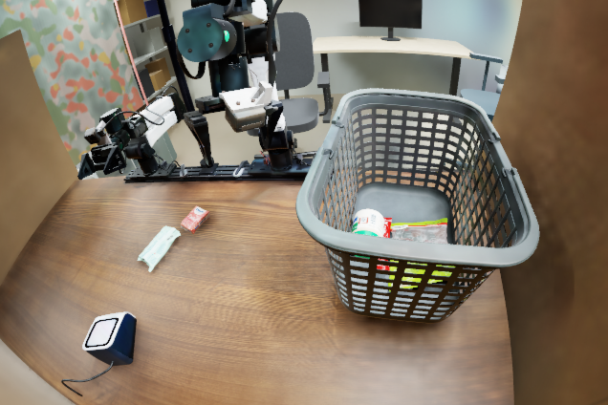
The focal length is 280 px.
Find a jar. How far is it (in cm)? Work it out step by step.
Pixel: (366, 219)
Edges: (353, 220), (384, 224)
Size in pixels = √((384 - 353)² + (224 - 220)²) = 31 px
Real size ≈ 6.3 cm
Distance = focal length × real size / size in pixels = 280 × 6.3 / 31 = 56.9 cm
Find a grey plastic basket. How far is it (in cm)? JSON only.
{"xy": [394, 203], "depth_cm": 67.8}
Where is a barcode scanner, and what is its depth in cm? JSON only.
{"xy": [110, 330], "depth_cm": 44.7}
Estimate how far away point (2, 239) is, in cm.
60.3
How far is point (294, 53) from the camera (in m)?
1.735
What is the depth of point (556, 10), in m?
0.298
